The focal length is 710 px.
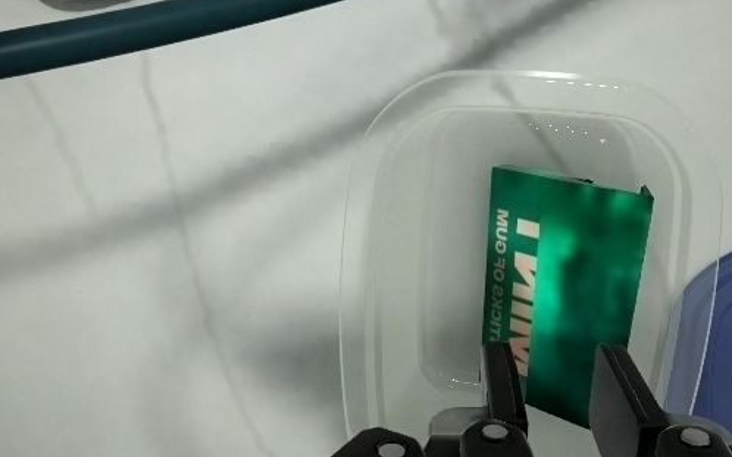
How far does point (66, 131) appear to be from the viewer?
31.8 cm

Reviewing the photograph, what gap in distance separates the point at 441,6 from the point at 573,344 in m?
0.13

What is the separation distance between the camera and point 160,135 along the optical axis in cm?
30.7

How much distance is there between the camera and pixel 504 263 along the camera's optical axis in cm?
27.0

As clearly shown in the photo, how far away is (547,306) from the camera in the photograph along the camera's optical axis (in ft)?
0.85

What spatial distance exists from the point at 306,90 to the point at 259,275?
0.278ft

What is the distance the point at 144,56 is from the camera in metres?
0.30

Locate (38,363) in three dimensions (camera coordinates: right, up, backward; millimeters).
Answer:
(-162, -67, -359)

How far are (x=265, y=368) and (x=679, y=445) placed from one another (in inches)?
9.27

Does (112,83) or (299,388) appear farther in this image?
(299,388)

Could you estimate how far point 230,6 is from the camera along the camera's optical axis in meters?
0.15

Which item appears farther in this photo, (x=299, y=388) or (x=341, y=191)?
(x=299, y=388)

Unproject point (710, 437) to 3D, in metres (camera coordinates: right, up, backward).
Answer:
(0.060, -0.036, -0.119)

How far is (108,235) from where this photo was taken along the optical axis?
328 mm

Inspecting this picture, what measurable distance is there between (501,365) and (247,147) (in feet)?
0.59

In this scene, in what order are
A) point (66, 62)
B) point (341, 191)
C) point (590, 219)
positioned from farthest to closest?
point (341, 191)
point (590, 219)
point (66, 62)

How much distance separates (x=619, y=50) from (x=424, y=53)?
72 millimetres

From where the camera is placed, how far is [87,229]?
330 millimetres

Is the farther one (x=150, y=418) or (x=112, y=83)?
(x=150, y=418)

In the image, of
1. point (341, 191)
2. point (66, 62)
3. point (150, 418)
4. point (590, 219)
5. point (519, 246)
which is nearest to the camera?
point (66, 62)

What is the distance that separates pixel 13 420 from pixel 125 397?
0.229 feet

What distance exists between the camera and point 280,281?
1.030 ft

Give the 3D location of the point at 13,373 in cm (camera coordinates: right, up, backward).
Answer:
(-17.7, -7.4, -36.5)
